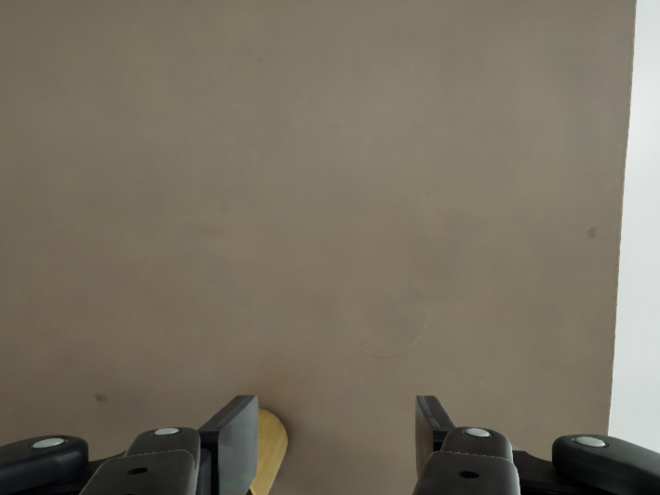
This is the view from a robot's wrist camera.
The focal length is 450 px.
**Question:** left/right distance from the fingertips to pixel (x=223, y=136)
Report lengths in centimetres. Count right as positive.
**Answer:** -15

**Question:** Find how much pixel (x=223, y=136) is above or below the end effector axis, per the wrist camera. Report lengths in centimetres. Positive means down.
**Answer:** -22

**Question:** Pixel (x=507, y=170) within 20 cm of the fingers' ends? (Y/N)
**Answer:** N

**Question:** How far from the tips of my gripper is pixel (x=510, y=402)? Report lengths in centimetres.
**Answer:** 45

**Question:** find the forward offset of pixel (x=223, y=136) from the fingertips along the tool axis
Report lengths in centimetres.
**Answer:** 36

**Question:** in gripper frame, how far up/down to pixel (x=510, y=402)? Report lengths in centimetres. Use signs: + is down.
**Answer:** 9

